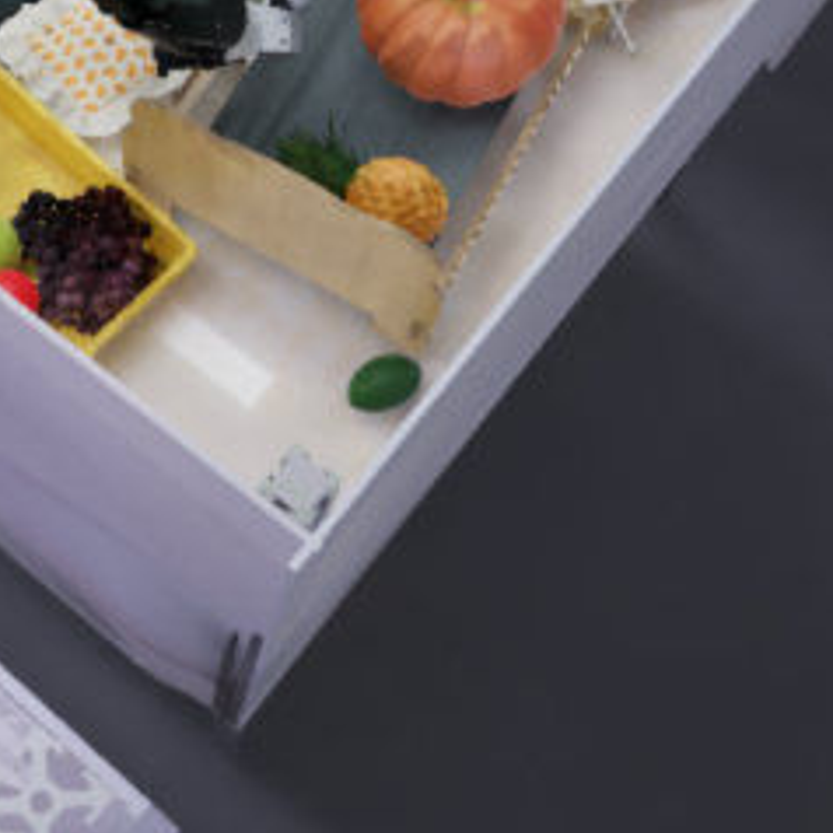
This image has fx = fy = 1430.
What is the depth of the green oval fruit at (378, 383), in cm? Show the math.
Real span ≈ 8.0 cm
Edges: (350, 383), (423, 383)
Span in pixels = 423 − 350 = 73 px
Depth = focal length × real span ÷ span in pixels = 1430 × 8.0 ÷ 73 = 156.7 cm
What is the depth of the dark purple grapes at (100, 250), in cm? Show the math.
Real span ≈ 13.6 cm
Edges: (35, 271), (149, 236)
Span in pixels = √((149 − 35)² + (271 − 236)²) = 119 px
Depth = focal length × real span ÷ span in pixels = 1430 × 13.6 ÷ 119 = 163.4 cm
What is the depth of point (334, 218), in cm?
143.4
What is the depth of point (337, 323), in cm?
163.2
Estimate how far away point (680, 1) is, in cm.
181.7
